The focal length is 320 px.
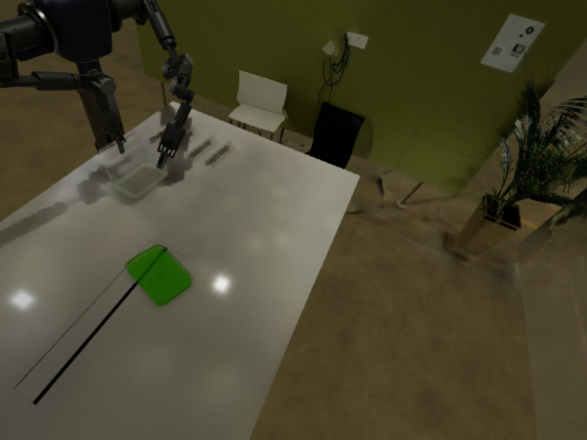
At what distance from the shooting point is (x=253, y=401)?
0.995 m

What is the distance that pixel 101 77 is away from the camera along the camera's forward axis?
1.153 m

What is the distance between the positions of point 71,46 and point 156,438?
151.0cm

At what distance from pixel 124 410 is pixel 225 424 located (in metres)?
0.294

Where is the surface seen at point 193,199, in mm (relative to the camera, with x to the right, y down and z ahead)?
(-467, -96, 1474)

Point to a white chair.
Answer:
(260, 91)

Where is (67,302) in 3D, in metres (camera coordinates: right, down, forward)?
(-0.778, 0.284, 1.078)

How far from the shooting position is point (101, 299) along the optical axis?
3.630 ft

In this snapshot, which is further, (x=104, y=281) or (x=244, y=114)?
(x=244, y=114)

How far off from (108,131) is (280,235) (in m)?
0.864

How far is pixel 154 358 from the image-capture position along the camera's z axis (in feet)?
3.345

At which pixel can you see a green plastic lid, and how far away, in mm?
(160,286), 1175 mm

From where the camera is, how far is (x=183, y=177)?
1.550m

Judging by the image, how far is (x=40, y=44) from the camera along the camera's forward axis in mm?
1255

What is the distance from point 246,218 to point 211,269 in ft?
0.994

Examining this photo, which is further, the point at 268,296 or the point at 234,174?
the point at 234,174

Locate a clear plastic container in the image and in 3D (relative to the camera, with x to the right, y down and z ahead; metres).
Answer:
(140, 165), at (-0.751, -0.267, 1.548)

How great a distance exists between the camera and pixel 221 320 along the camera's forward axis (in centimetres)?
113.7

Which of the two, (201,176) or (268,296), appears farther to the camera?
(201,176)

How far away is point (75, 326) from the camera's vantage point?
1.035m
